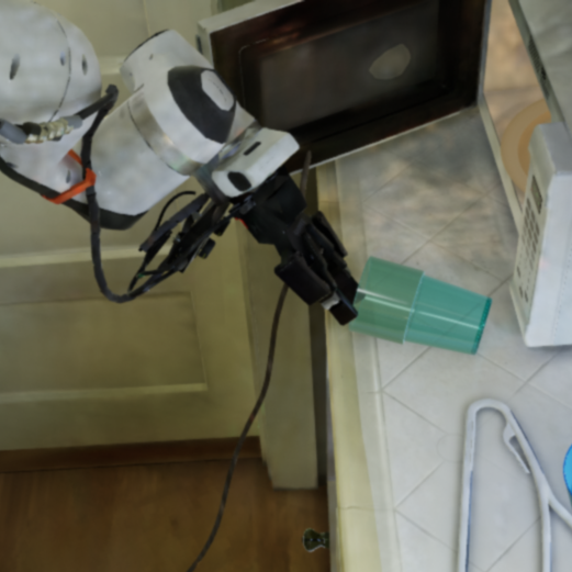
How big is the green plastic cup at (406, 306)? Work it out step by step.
Physical span ≈ 13.9 cm
Opposite edges: (357, 292), (484, 328)
Span in pixels = √((484 - 357)² + (328 - 292)²) = 132 px
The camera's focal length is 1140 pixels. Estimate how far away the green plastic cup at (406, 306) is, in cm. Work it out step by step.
Distance = focal length × physical span / span in pixels = 1140 × 13.9 / 132 = 120.0 cm
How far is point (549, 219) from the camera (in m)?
1.09
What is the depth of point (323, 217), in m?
1.26
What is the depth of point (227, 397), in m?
2.25
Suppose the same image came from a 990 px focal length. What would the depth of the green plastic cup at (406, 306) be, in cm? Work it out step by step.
Distance = focal length × physical span / span in pixels = 990 × 13.9 / 132 = 104.2 cm
